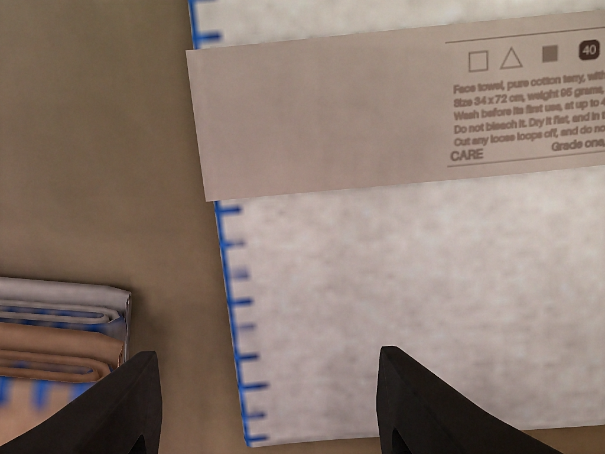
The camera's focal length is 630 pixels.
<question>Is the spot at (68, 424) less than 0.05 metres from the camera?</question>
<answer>No.</answer>
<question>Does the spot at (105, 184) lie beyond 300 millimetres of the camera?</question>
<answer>No.</answer>
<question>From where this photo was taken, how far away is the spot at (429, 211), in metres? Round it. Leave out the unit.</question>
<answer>0.18</answer>
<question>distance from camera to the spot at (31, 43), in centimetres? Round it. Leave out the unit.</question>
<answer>19</answer>
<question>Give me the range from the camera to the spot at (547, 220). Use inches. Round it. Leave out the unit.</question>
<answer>7</answer>
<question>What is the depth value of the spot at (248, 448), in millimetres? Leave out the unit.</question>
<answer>228</answer>
